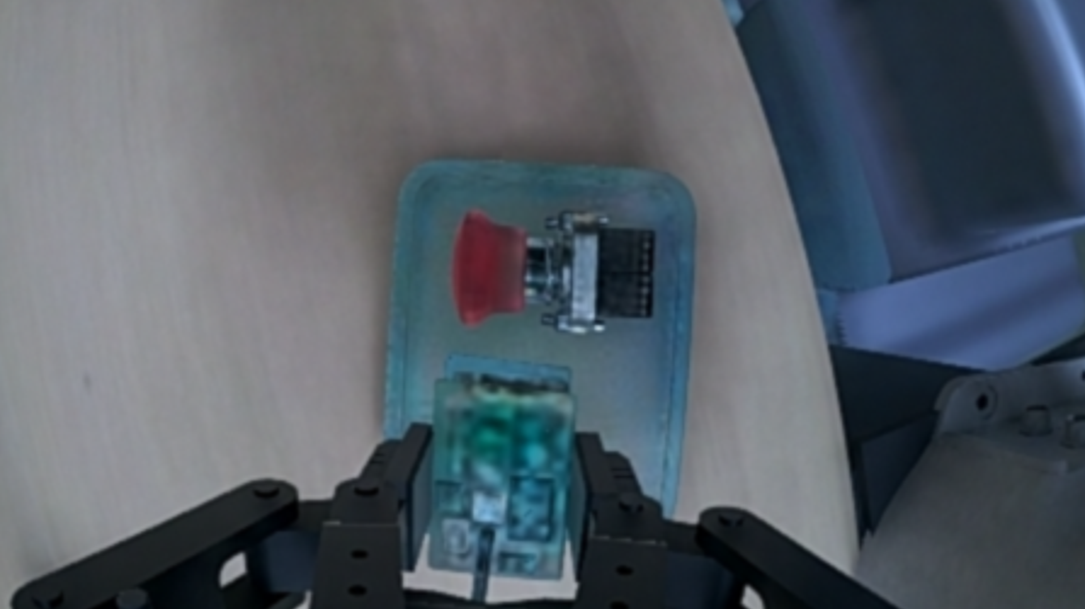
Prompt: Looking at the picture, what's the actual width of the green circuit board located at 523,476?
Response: 3.3 cm

